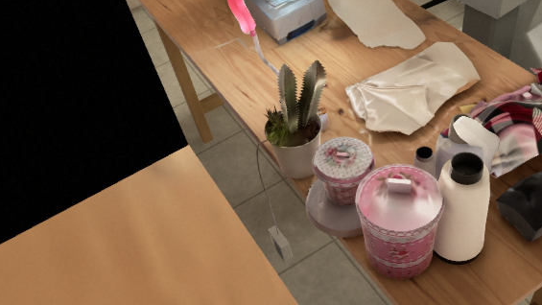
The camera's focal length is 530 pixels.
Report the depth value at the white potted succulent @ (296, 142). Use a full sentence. In this image, the depth of the white potted succulent @ (296, 142) is roughly 106.1 cm.
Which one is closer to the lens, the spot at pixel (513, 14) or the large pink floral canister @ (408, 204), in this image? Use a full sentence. The nearer to the camera, of the spot at pixel (513, 14) and the large pink floral canister @ (408, 204), is the large pink floral canister @ (408, 204).
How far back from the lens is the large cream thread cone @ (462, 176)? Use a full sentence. Seen from the camera, the large cream thread cone @ (462, 176) lies at a depth of 79.7 cm.
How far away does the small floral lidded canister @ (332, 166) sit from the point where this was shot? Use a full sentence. Relative to the camera, the small floral lidded canister @ (332, 166) sits at a depth of 97.7 cm.
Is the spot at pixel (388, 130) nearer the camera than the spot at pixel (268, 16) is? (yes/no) yes
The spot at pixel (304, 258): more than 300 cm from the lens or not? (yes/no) no
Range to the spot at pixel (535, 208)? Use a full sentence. Along the camera's viewing axis, the spot at pixel (535, 208) is 89.8 cm out.
